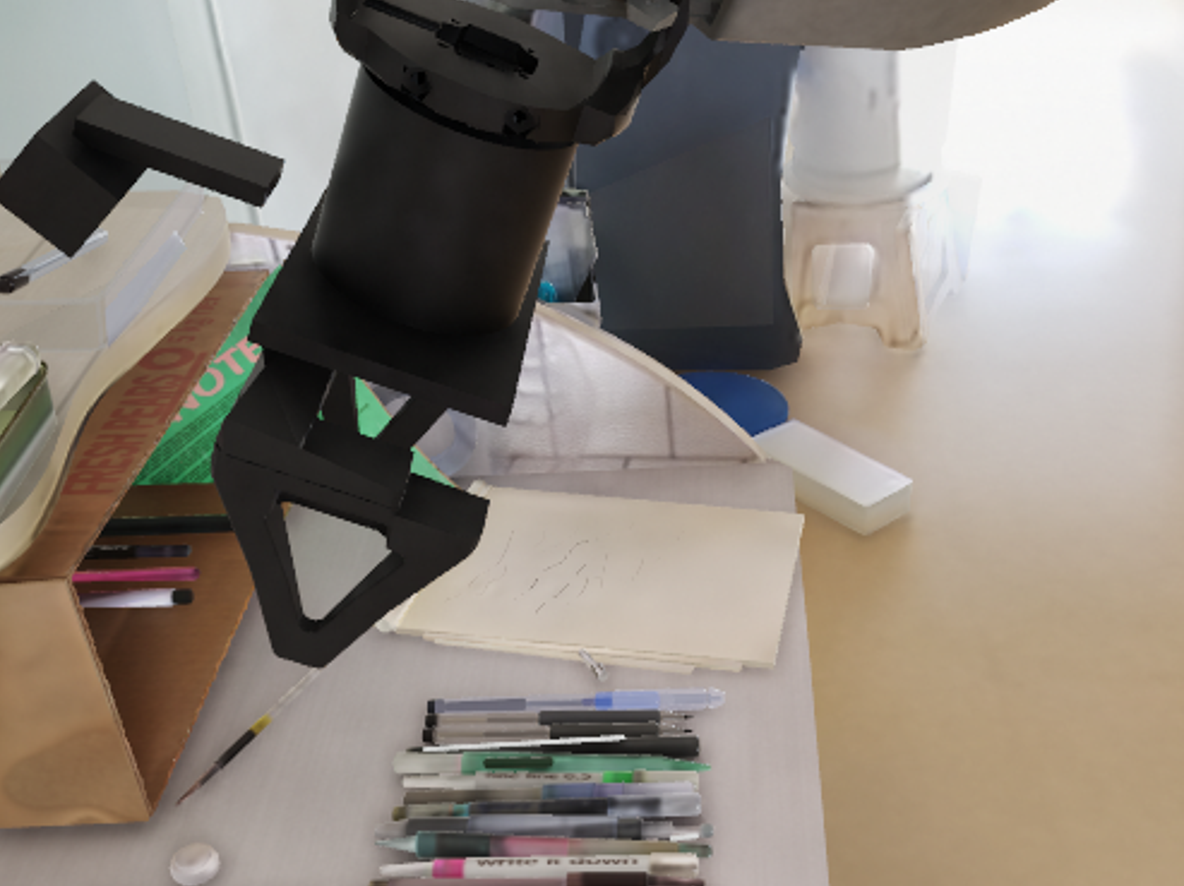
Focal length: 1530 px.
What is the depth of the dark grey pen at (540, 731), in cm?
69.3
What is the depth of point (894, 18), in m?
0.398
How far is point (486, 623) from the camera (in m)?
0.761
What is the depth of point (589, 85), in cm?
37.8
